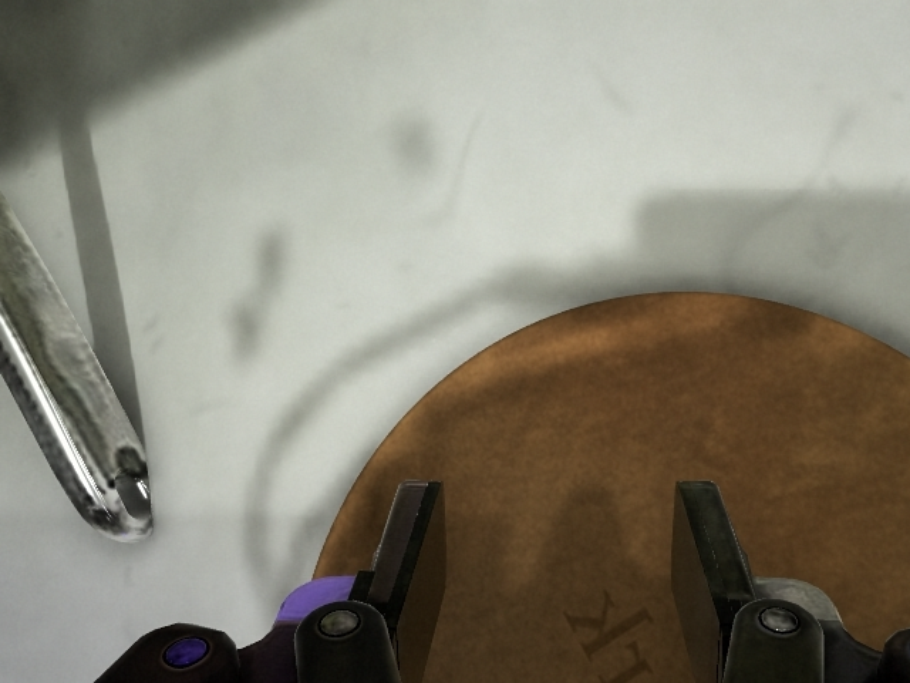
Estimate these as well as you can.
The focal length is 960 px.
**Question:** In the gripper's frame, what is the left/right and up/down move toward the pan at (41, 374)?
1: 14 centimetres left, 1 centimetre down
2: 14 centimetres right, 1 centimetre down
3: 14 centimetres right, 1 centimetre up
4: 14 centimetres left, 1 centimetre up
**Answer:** 1

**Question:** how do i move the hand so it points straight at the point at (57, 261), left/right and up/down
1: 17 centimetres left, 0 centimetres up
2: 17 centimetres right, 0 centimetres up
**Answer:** 1

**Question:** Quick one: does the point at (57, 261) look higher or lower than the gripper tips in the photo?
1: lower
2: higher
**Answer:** 2

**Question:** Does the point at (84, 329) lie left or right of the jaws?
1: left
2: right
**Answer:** 1

